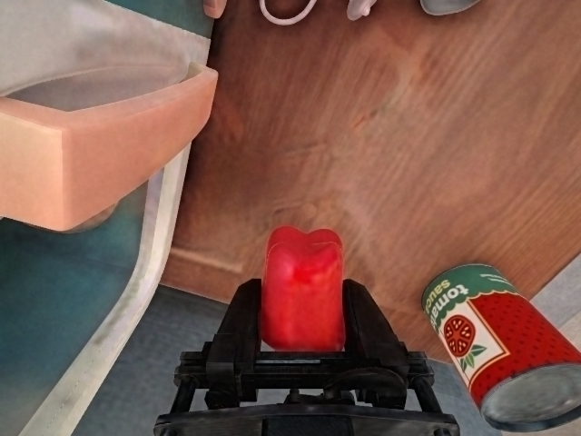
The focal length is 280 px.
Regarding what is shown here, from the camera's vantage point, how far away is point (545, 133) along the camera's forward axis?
0.163m

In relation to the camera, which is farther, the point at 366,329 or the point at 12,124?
the point at 366,329

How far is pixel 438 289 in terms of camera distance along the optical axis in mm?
206

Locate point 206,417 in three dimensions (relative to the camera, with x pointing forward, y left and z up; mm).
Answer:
(90, 27, -64)

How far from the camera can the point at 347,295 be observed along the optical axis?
13.3 cm

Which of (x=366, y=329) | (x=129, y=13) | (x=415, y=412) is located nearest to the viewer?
(x=129, y=13)

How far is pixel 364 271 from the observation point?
21.1 centimetres

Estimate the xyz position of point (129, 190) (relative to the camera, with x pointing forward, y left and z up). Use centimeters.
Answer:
(6.3, 3.6, 0.6)

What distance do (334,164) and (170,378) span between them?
20.2 cm

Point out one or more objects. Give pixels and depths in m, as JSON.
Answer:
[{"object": "tall can", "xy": [494, 331], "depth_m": 0.161}, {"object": "red bell pepper", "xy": [301, 308], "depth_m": 0.121}]

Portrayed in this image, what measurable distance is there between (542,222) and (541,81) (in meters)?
0.095

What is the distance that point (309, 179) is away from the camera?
176 millimetres

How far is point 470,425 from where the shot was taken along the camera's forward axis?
0.865 ft

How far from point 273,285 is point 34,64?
0.101m

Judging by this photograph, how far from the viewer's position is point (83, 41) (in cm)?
5.4

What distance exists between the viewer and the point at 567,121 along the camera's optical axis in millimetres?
159

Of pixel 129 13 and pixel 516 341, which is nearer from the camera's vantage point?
pixel 129 13

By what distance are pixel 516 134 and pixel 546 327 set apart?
111 millimetres
